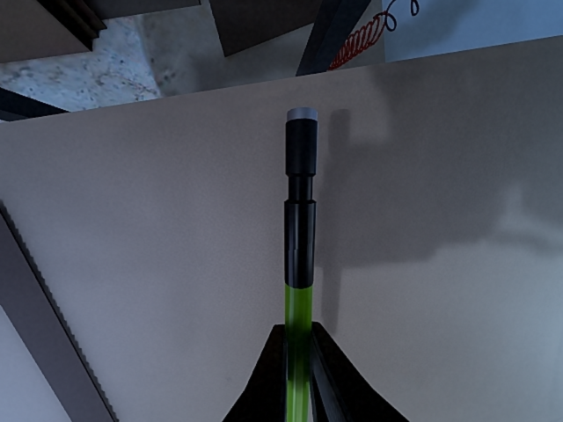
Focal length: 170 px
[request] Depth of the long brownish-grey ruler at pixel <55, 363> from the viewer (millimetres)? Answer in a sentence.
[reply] I'd estimate 103 mm.
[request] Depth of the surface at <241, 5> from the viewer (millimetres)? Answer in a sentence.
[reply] I'd estimate 563 mm.
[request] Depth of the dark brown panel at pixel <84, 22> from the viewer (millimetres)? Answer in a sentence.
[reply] I'd estimate 633 mm.
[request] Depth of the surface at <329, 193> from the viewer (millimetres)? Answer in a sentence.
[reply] I'd estimate 107 mm.
